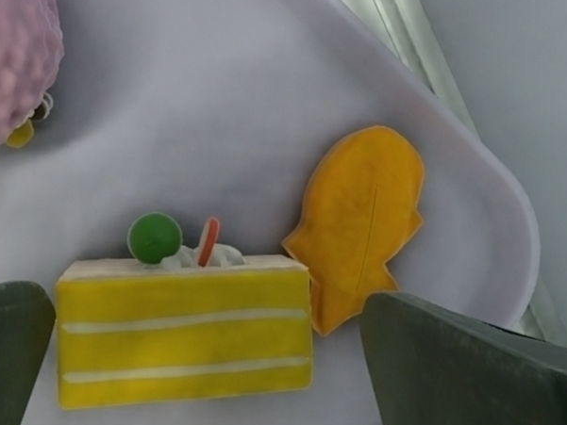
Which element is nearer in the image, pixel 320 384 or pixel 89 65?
pixel 89 65

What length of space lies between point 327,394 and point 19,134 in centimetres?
12.2

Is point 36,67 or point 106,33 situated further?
point 106,33

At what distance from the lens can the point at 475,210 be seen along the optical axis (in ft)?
0.56

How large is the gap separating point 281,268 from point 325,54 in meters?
0.07

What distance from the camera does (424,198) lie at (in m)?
0.17

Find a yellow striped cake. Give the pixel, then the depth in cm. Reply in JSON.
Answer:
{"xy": [108, 351], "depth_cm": 11.5}

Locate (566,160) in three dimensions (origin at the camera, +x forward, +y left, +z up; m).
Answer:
(0.205, -0.110, 0.020)

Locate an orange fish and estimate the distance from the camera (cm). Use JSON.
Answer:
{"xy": [354, 184], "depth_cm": 14.5}

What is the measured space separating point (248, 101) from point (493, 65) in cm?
11.8

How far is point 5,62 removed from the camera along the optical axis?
0.09 meters

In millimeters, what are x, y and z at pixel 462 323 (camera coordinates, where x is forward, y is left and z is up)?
(88, -30, -19)

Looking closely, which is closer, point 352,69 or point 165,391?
point 165,391

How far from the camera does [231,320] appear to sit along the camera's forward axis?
124 mm

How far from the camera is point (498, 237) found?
0.17m

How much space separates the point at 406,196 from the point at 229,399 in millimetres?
83

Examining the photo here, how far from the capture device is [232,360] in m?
0.12

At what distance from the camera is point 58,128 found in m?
0.13

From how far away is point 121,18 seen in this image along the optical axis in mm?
137
